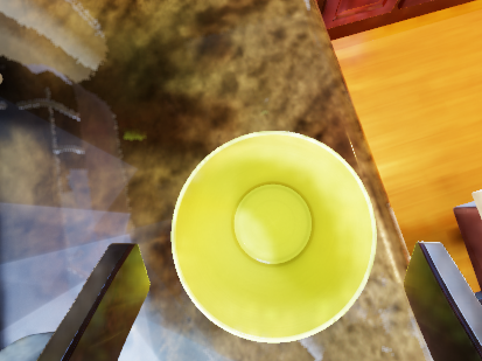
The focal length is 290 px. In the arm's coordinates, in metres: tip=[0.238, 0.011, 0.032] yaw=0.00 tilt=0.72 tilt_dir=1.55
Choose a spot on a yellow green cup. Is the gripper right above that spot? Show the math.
Yellow green cup: at (281, 195)
Where the gripper would land: (273, 225)
Offset right in the picture ≈ 0.006 m
Offset up in the picture ≈ 0.019 m
Picture right, in the arm's axes = (cos(yaw), sin(yaw)) = (cos(0.00), sin(0.00)) = (1.000, 0.000)
Picture up, in the arm's axes = (-sin(yaw), cos(yaw)) = (0.000, 1.000)
Move = offset right × picture right + offset up × picture up = 0.006 × (1.000, 0.000) + 0.019 × (0.000, 1.000) = (0.006, 0.019) m
Target = tip + move = (0.238, 0.011) + (0.006, 0.019) = (0.244, 0.030) m
Length of the move = √(0.006² + 0.019²) = 0.01992 m
Lined up (within 0.02 m)? 0.01992 < 0.02, so yes
